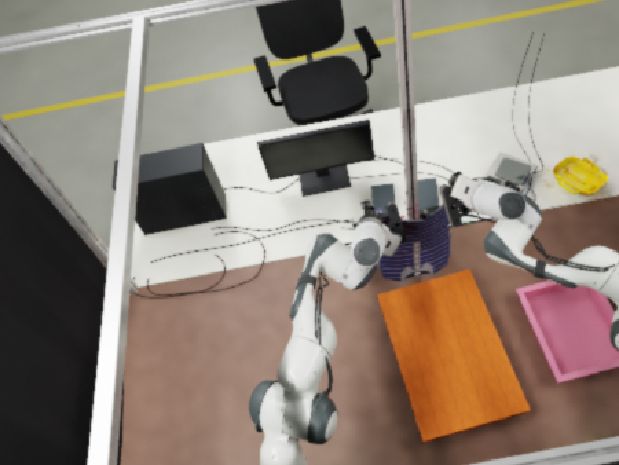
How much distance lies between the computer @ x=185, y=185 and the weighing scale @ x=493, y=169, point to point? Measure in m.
1.29 metres
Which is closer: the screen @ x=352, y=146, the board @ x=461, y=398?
the board
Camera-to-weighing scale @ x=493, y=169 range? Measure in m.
2.55 metres
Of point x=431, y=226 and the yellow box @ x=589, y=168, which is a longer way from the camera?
the yellow box @ x=589, y=168
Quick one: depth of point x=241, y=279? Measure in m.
2.49 metres
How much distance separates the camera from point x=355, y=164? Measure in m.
2.74 metres
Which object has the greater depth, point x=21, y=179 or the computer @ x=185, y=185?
the computer @ x=185, y=185
